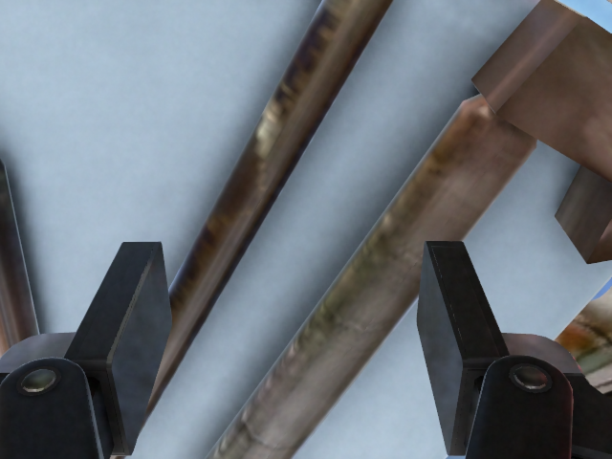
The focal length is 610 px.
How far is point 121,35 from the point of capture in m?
0.16

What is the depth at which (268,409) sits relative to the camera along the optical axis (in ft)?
0.64

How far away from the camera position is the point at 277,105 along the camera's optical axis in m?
0.15

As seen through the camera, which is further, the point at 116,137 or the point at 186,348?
the point at 186,348

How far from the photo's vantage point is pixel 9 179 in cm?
17.6

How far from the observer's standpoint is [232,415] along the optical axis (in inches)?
8.84

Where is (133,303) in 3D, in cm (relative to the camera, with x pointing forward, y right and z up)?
(10.7, -3.0, -1.3)

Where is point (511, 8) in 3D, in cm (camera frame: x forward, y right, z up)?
(15.5, 5.2, 5.6)

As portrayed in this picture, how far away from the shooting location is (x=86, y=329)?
101mm

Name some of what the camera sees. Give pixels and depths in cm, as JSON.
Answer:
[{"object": "slender metal rod", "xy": [273, 164], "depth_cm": 15.9}]

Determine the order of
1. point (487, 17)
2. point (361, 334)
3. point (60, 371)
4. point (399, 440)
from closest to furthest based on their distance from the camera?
point (60, 371), point (487, 17), point (361, 334), point (399, 440)

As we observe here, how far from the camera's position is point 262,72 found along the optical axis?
6.34 inches

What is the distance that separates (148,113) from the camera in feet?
0.55

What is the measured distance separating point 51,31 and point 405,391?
161 mm

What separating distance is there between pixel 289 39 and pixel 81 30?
5.3cm

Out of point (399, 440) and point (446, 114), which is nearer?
point (446, 114)

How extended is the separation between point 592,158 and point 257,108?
3.35 inches

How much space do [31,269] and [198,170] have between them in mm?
65
